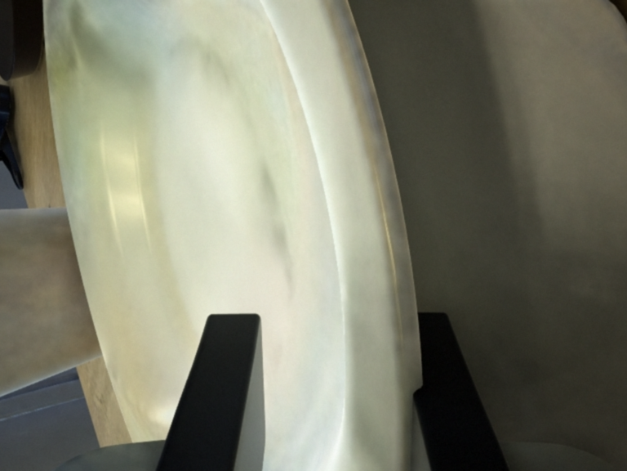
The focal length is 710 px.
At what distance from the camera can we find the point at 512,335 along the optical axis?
3.51 inches

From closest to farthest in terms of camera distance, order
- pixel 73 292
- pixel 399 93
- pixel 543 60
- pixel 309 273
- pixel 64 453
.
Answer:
pixel 543 60 < pixel 399 93 < pixel 309 273 < pixel 73 292 < pixel 64 453

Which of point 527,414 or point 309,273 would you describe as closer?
point 527,414

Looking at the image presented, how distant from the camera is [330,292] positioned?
122mm

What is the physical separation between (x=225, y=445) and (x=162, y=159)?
0.132 metres

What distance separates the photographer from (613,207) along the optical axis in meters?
0.072

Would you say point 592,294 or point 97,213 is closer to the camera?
point 592,294

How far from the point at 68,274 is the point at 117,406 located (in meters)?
0.109

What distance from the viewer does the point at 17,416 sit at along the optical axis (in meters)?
1.197

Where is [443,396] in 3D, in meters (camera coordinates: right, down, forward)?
(0.014, 0.017, 0.074)

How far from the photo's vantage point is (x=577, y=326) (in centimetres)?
8.0

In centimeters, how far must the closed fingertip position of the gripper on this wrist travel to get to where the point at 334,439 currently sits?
3.2

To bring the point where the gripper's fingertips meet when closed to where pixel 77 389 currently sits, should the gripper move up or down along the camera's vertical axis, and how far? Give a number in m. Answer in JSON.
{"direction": "down", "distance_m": 0.241}

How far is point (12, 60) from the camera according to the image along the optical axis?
325mm

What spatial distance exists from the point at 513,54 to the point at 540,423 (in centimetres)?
4.5

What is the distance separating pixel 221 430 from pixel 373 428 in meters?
0.024

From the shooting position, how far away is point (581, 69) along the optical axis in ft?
0.238

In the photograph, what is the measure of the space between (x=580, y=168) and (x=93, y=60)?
14.6cm

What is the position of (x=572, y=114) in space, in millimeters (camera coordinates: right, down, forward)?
(28, -13, 75)

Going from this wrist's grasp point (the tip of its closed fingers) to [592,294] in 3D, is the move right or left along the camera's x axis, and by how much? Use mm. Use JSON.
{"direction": "right", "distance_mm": 28}

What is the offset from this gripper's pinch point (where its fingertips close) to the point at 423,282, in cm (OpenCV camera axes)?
(1.4, -1.3, 0.4)

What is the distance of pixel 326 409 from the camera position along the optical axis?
0.132 meters

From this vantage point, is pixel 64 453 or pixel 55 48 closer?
pixel 55 48

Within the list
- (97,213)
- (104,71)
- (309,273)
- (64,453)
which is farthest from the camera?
(64,453)

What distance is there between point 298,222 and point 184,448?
0.066m

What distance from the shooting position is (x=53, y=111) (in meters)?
0.211

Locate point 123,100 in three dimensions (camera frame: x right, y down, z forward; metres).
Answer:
(-0.051, -0.036, 0.191)
